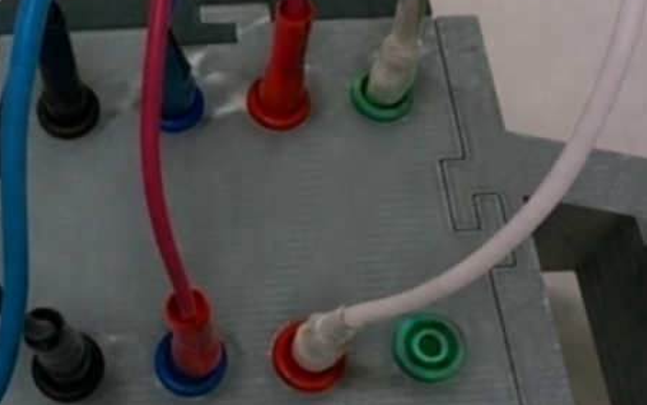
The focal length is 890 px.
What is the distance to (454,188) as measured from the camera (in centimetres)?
19.2

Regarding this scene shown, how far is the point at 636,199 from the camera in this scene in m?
0.198

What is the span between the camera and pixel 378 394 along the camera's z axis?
17.0 cm

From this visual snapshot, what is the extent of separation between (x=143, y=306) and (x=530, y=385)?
0.245ft

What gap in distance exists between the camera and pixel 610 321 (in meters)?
0.208

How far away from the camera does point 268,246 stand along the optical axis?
7.06 inches

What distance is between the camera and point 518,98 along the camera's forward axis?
12.22 inches

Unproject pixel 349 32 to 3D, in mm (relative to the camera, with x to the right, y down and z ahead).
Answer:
(5, -39, 206)

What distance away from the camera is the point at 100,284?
17.0 centimetres

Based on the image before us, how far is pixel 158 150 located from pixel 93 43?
0.098 meters

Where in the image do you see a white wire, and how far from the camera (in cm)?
(586, 132), 10.8 cm

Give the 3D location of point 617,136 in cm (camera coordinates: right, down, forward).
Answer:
(9.4, -2.1, 30.9)

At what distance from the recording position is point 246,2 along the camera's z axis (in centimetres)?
20.5

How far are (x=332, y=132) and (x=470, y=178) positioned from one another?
30 mm

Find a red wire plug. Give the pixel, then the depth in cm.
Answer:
[285, 45], 17.0 cm

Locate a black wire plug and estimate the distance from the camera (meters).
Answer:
[50, 63], 0.163 meters
